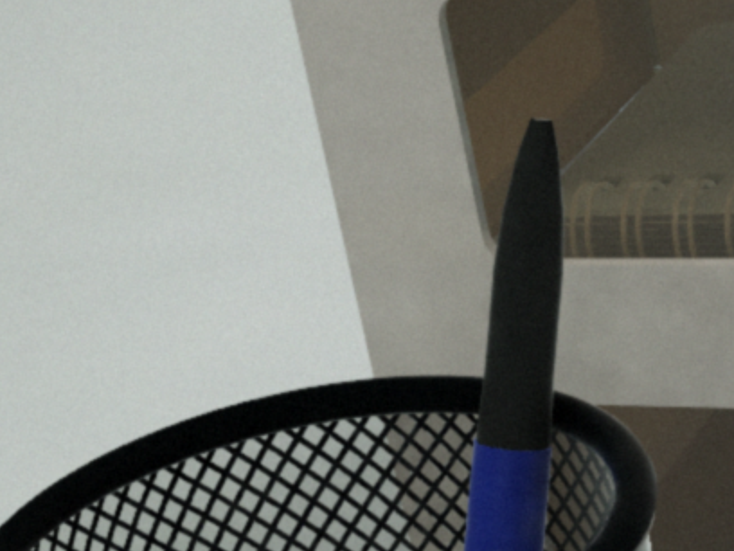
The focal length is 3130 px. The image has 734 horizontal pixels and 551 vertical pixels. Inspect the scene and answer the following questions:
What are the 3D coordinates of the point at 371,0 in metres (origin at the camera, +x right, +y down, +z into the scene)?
(0.001, -0.041, 0.473)

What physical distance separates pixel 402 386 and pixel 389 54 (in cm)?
6.3

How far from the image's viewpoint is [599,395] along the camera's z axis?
0.484 metres

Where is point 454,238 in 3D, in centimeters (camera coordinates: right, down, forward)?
(1.4, -0.6, 48.4)

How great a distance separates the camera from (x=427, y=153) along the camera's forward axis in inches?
18.89

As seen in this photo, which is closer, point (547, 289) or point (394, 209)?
point (547, 289)

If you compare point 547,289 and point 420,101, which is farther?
point 420,101

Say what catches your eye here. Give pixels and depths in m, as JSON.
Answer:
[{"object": "blue pen", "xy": [515, 530], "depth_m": 0.410}]

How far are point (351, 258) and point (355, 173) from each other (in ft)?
0.049

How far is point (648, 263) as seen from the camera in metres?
0.471

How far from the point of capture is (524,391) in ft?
1.338

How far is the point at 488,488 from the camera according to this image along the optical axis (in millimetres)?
410

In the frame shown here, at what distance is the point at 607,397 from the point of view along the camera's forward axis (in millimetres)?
484

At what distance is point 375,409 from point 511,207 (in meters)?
0.045

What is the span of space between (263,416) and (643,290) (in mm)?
68

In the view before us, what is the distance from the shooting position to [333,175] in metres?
0.489

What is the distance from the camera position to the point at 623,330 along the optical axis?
0.477 m
